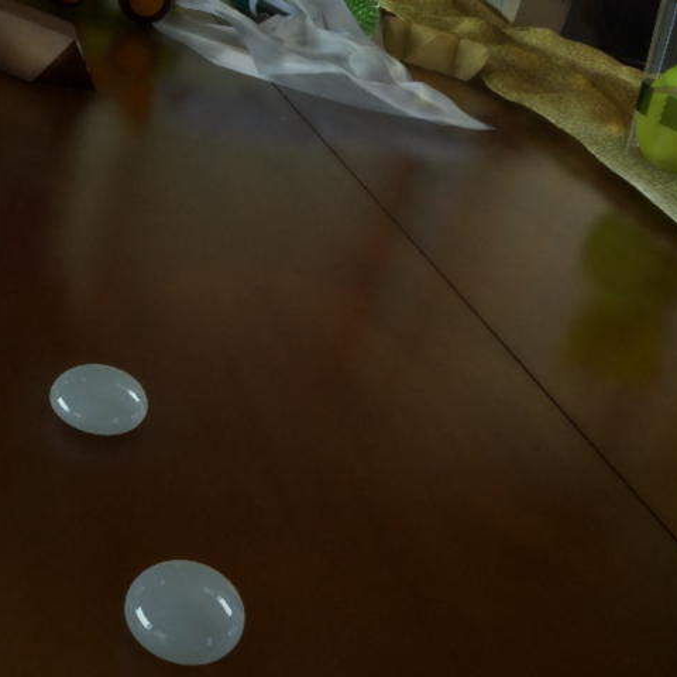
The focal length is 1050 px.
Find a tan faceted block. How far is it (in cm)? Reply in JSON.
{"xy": [397, 40], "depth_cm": 69.2}
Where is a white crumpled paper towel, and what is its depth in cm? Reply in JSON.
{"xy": [281, 52], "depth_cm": 48.7}
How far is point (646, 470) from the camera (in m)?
0.260
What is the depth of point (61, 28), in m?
0.400
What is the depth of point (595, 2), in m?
0.905
